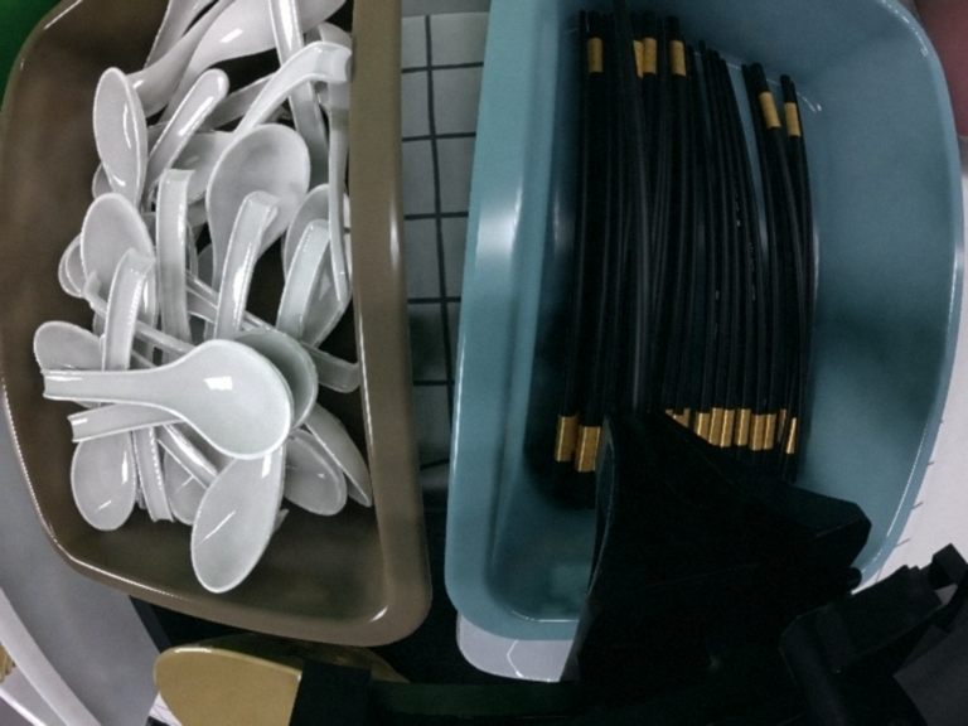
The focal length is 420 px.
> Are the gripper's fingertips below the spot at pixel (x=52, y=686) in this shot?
no
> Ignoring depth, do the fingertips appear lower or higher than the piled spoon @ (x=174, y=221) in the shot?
lower
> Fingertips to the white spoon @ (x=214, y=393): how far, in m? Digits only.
0.146
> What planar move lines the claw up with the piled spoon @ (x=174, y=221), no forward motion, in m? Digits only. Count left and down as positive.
(0.165, -0.066)
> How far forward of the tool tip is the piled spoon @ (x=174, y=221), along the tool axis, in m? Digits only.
0.042
